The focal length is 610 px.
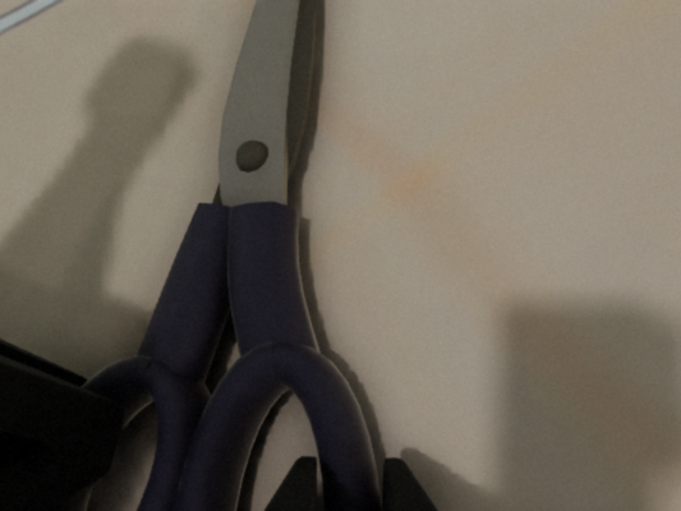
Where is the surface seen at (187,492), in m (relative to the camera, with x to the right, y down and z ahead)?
(-0.027, 0.042, 0.108)

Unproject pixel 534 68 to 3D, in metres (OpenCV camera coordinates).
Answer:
(0.044, -0.042, 0.139)

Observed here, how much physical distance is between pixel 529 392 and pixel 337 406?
3.6 cm

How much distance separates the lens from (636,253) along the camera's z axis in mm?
118

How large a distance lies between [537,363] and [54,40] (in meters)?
0.17

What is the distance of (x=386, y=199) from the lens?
5.43 inches

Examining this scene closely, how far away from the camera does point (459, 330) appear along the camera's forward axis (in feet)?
0.40

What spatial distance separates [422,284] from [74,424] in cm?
7.3

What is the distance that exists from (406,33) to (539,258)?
0.07 metres

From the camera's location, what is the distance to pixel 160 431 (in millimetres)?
114

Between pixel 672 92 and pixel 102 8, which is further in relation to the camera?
pixel 102 8

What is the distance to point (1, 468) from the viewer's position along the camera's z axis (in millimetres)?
120

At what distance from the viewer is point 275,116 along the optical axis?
5.61 inches

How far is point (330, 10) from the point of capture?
0.537 ft

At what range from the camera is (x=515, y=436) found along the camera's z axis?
11.2 centimetres

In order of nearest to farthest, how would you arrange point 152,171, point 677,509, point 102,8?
point 677,509 < point 152,171 < point 102,8
